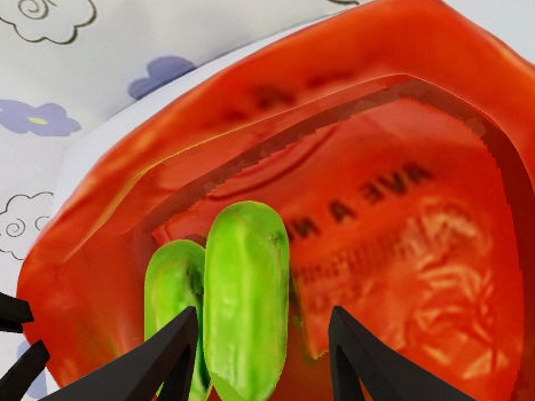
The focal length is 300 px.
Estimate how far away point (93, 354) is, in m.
0.116
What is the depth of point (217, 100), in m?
0.079
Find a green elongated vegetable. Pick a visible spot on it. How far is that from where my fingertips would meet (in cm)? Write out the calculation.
Where the fingertips would meet: at (263, 319), depth ≈ 11.0 cm
Green elongated vegetable: at (237, 348), depth ≈ 12.9 cm
Forward = object depth - fingertip depth = 12.9 - 11.0 = 1.9 cm
Right of the fingertips ≈ -1.1 cm
Down from the fingertips ≈ 2.2 cm
Total distance = sqrt(forward^2 + right^2 + down^2) = sqrt(1.9^2 + (-1.1)^2 + 2.2^2) = 3.1 cm
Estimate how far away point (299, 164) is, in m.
0.174
